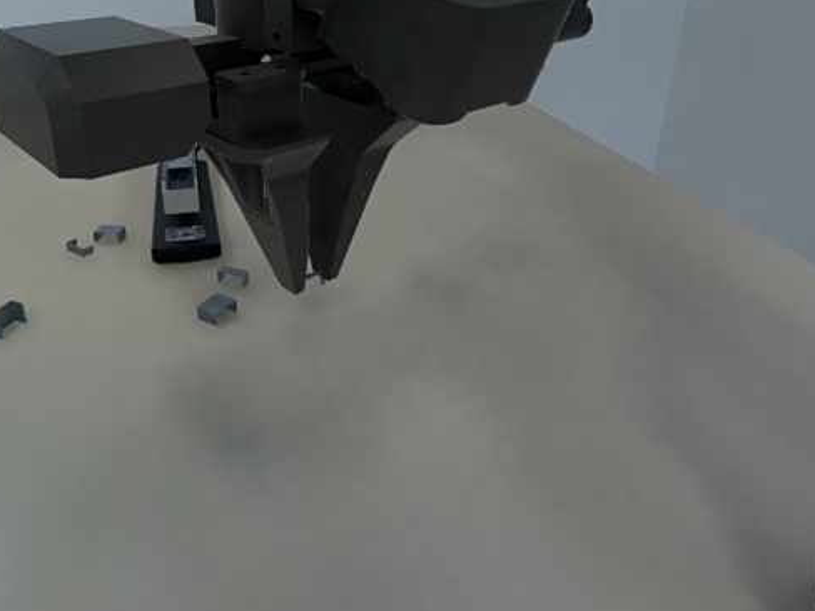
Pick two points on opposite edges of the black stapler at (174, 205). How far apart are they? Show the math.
True size ≈ 3.1 cm
Edge pixels: (153, 209), (213, 200)
Size in the image = √((213 − 153)² + (209 − 200)²) = 61 px
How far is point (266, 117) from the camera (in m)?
0.21
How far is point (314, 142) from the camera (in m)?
0.21
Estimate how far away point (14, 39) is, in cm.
18.2
